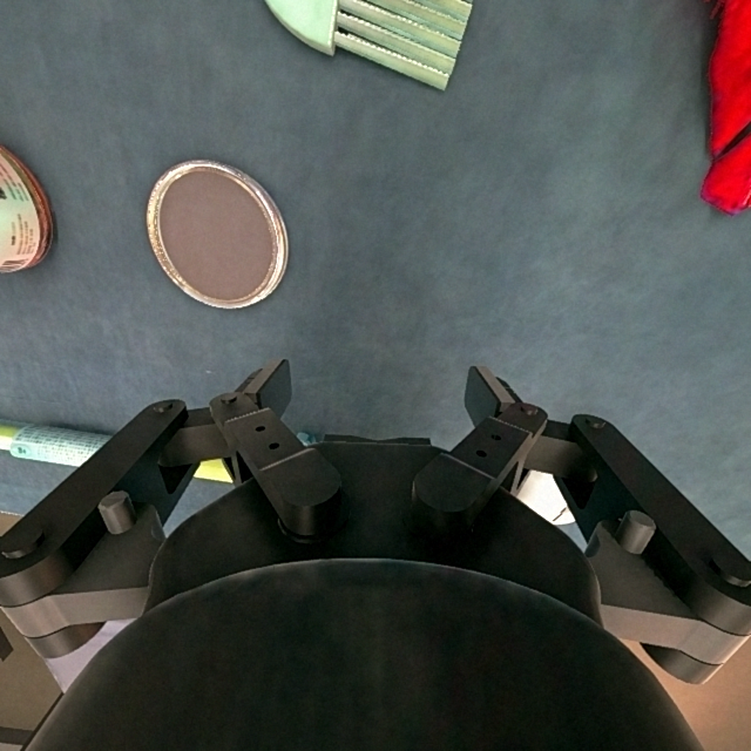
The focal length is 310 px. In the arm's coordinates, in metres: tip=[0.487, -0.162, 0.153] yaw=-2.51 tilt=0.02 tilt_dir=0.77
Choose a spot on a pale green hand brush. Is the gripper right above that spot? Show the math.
Pale green hand brush: pixel (425, 66)
Where the gripper would land: (381, 333)
Gap right in the picture ≈ 0.017 m
Gap up in the picture ≈ 0.142 m
Picture right, in the arm's axes = (cos(yaw), sin(yaw)) = (cos(-2.51), sin(-2.51)) = (-0.807, -0.590)
Picture up, in the arm's axes = (-sin(yaw), cos(yaw)) = (0.590, -0.807)
Move = gap right * picture right + gap up * picture up = 0.017 * (-0.807, -0.590) + 0.142 * (0.590, -0.807) = (0.070, -0.125) m
Target = tip + move = (0.487, -0.162) + (0.070, -0.125) = (0.557, -0.287) m
Distance to move = sqrt(0.070^2 + (-0.125)^2) = 0.143 m
Lined up (within 0.02 m)? 0.143 >= 0.02, so no
